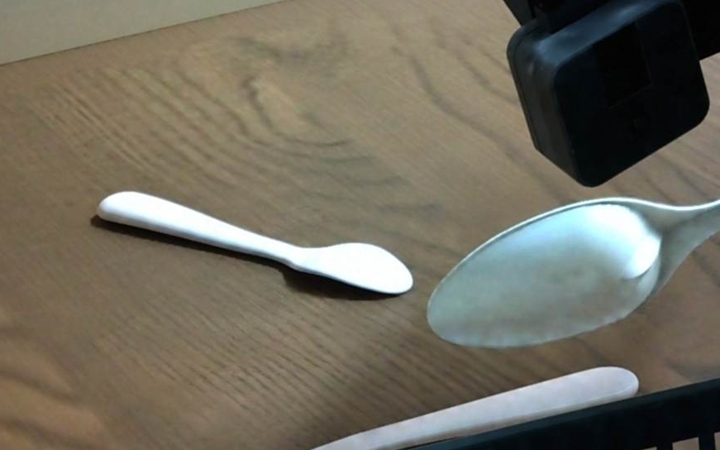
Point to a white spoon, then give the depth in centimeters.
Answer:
(510,279), 65.3 centimeters

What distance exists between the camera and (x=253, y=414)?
38.52 inches

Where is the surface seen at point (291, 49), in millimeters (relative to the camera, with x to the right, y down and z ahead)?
(-32, -82, 1325)

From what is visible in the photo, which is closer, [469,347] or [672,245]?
[672,245]

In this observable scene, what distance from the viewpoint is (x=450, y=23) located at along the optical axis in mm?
1337

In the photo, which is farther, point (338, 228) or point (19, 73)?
point (19, 73)

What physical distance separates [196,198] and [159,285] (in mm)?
85

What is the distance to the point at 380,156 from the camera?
1.19 meters

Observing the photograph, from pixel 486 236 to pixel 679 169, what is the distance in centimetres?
9.4

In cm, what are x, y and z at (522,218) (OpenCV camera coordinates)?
(6.4, -0.2, 111.3)

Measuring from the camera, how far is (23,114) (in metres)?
1.28

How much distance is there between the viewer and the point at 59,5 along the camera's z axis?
134.6 cm

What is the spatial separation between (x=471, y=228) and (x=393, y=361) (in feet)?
0.38

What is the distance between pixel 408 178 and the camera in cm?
116.4

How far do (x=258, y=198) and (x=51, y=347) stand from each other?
14.6 cm

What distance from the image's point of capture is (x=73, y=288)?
109.4cm

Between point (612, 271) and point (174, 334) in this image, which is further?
point (174, 334)

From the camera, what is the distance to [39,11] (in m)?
1.34
